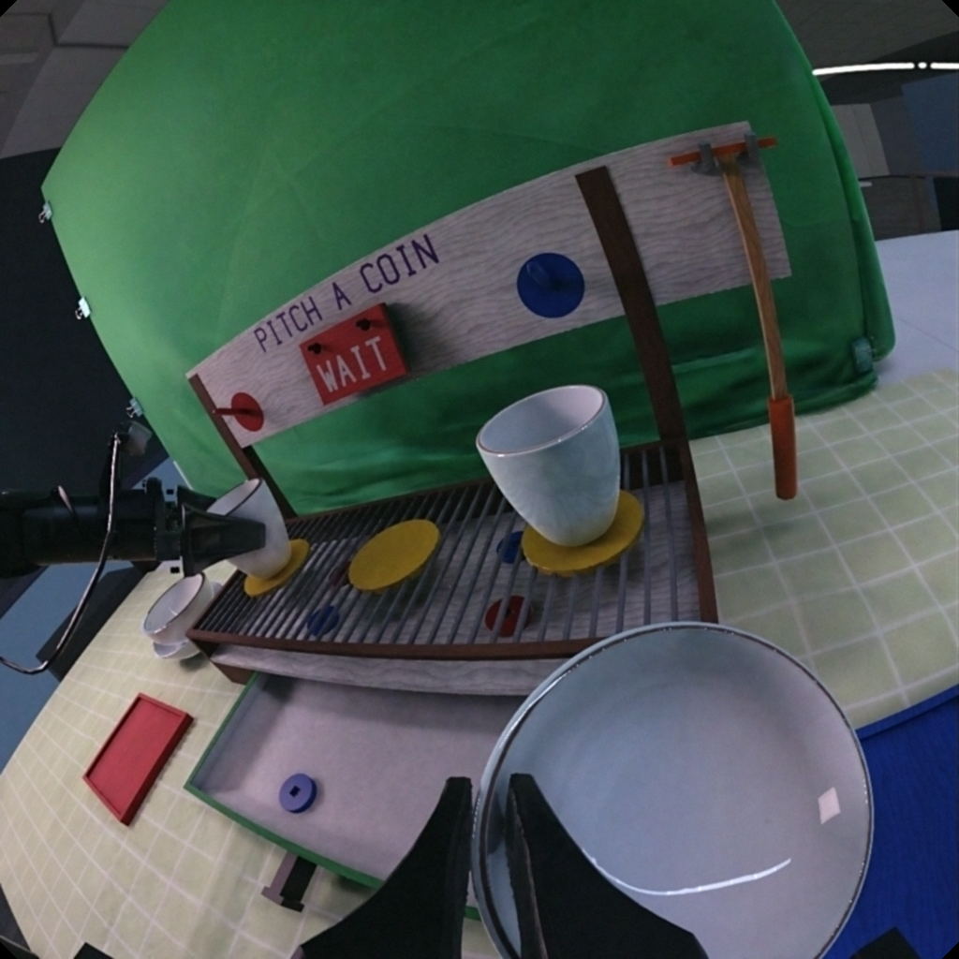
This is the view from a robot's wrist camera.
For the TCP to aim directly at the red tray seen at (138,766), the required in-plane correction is 13.5 inches to the left and 8.6 inches down.
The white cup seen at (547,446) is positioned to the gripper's right.
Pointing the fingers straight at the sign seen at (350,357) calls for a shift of 3.9 inches to the left and 6.2 inches up.
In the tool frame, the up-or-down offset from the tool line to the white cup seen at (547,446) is 3.5 inches up.
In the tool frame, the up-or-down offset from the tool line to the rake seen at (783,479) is 2.8 inches up.
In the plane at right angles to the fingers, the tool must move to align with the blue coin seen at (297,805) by 4.7 inches to the left and 5.4 inches down.
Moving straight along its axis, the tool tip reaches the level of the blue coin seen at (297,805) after 4.7 inches.
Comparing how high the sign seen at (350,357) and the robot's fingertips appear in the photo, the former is higher.
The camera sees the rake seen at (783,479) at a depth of 10.2 inches.
